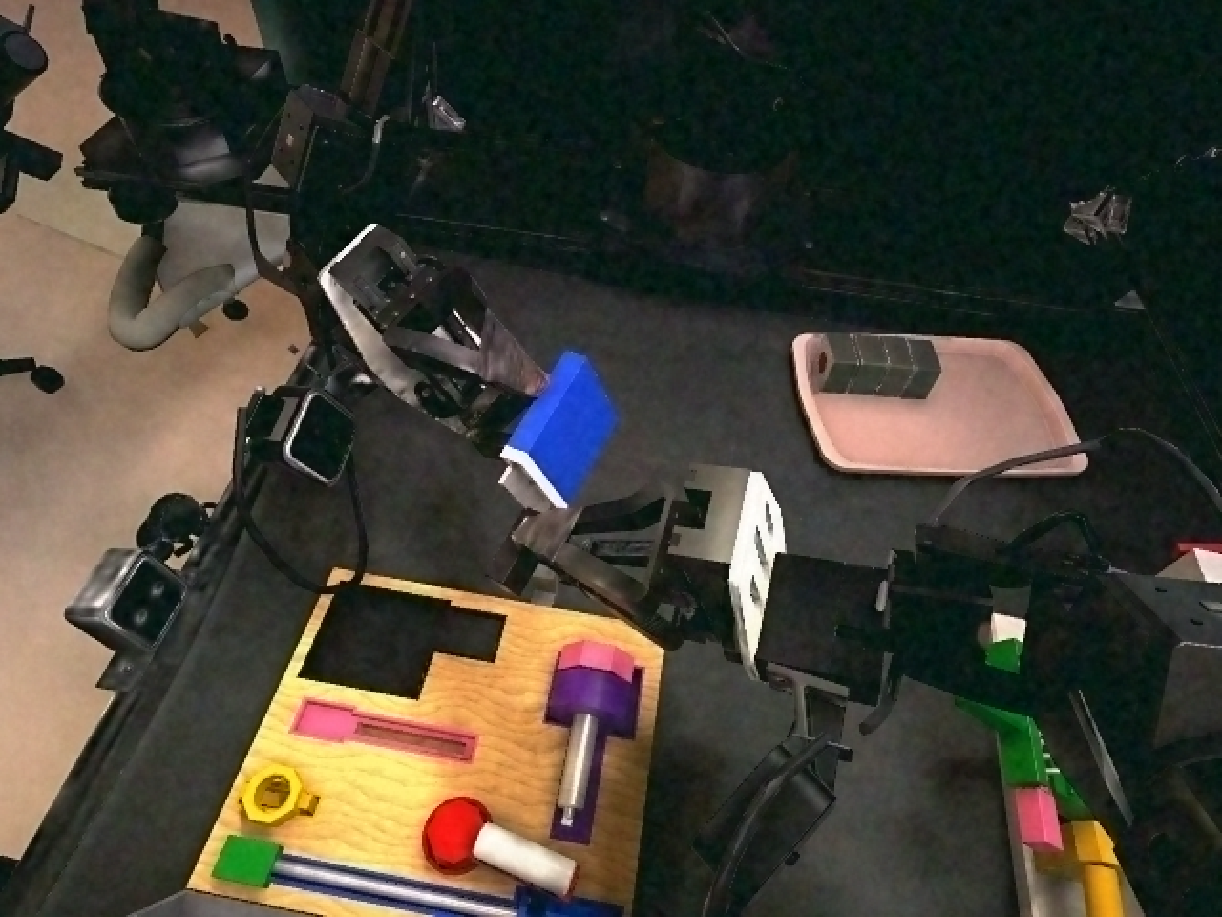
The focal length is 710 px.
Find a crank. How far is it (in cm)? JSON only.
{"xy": [466, 835], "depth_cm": 34.6}
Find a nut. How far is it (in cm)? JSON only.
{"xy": [281, 814], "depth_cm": 34.8}
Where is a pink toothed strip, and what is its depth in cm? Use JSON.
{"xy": [1045, 816], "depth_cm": 32.2}
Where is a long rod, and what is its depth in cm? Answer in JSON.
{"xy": [291, 866], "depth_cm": 34.5}
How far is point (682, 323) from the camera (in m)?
0.64
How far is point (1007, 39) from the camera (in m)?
0.66
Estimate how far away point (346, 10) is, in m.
0.78
